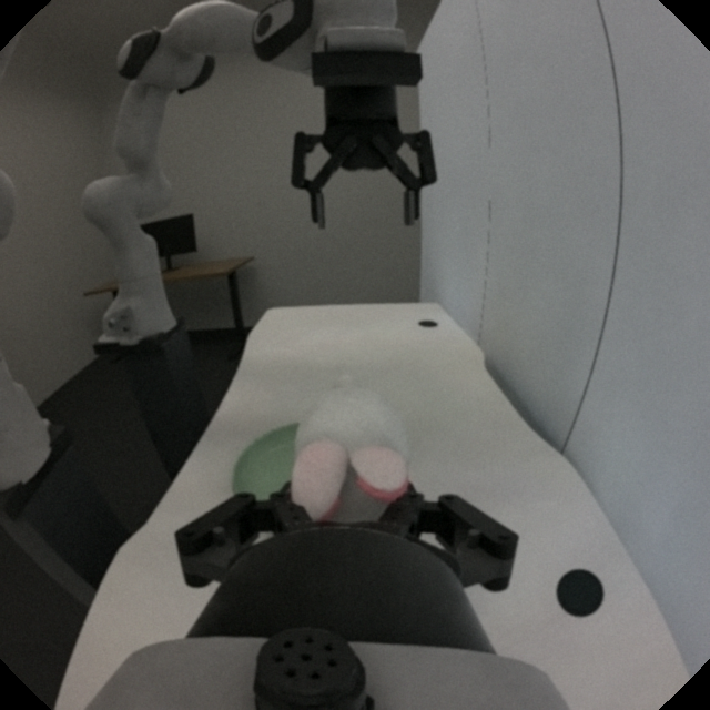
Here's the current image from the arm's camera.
Compute the depth of the white rabbit doll at [342, 475] in camera coordinates.
A: 32 millimetres
B: 68 millimetres
C: 146 millimetres
Answer: C: 146 millimetres
does pixel [128, 343] sit closer to the lens than pixel [27, 484] does
A: Yes
B: No
Answer: B: No
Looking at this photo, what's the depth of pixel [211, 559]?
A: 96 millimetres
B: 137 millimetres
Answer: A: 96 millimetres
For this image, is pixel [198, 635] less than 20 millimetres away from the camera?
A: No
B: Yes
Answer: A: No
How far away does pixel [154, 341] sit from the point where this was shot?
A: 628 millimetres
B: 149 millimetres
C: 306 millimetres
Answer: A: 628 millimetres
From the camera, how far is pixel [68, 477]?
A: 189 millimetres
B: 488 millimetres
C: 303 millimetres
Answer: C: 303 millimetres
camera to pixel [271, 16] distance pls
A: 201 millimetres
B: 350 millimetres
C: 609 millimetres
Answer: A: 201 millimetres
